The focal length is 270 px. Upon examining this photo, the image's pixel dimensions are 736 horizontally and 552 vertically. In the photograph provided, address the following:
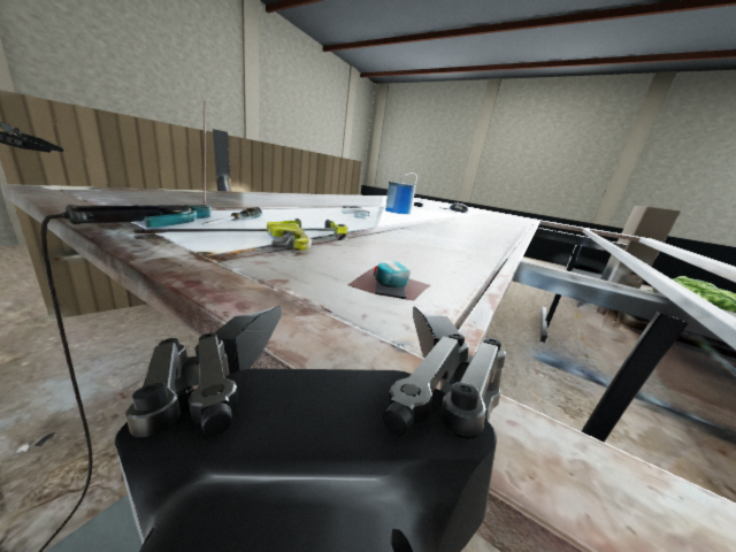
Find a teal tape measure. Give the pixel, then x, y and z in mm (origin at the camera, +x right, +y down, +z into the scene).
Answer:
(398, 270), at (53, -8, 461)

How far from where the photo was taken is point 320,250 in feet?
2.137

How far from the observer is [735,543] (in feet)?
0.539

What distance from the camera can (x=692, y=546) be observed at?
15.9cm

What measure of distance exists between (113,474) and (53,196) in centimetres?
99.5

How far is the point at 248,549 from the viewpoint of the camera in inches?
1.29

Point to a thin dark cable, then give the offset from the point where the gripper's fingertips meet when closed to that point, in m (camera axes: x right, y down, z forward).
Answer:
[60,319], offset (-0.653, 0.073, 0.407)

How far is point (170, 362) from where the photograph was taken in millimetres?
84

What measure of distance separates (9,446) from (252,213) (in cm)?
135.2

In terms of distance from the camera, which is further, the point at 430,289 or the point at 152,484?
the point at 430,289

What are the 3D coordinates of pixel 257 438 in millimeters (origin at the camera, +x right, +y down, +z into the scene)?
(-26, 38, 63)

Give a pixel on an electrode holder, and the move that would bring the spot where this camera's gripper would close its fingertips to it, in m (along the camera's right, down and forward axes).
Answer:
(97,214), offset (-0.561, -0.152, 0.394)

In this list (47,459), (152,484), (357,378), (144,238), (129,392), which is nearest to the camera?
(152,484)

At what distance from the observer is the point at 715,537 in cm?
16.6

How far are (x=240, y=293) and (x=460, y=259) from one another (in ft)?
1.922

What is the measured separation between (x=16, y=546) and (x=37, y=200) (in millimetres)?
1016

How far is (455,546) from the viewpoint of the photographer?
59mm

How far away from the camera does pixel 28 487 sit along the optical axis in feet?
3.079

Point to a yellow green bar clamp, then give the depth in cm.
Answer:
(289, 234), 66.4 cm

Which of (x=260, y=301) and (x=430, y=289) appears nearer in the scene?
(x=260, y=301)

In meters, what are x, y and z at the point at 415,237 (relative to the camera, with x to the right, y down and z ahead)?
(0.178, -0.141, 0.989)

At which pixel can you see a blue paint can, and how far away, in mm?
[395, 200], 1513 mm
